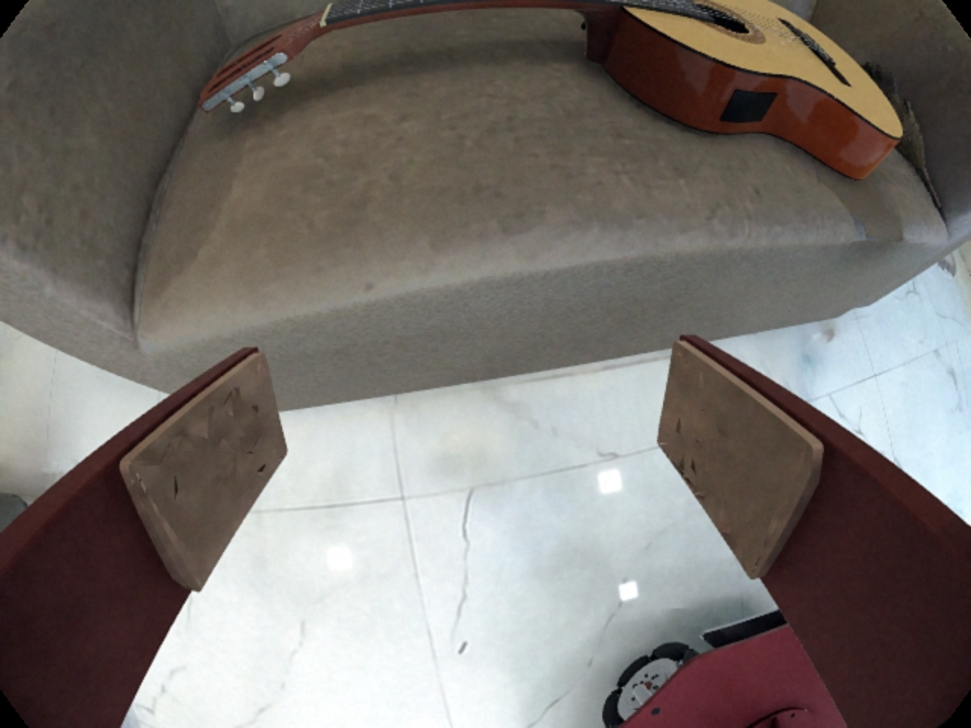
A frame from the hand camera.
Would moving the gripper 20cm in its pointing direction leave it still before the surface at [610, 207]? yes
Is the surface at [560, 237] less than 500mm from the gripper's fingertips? yes
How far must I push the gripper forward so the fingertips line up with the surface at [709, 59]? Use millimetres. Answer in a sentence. Moving straight along its axis, the tool tip reaches the level of the surface at [709, 59] after 293mm.
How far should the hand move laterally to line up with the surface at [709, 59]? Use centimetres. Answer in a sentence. The left/right displacement of the surface at [709, 59] relative to the tool tip is 23.4cm right.
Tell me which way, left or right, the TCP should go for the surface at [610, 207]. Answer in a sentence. To line up with the surface at [610, 207], the gripper must shift right.
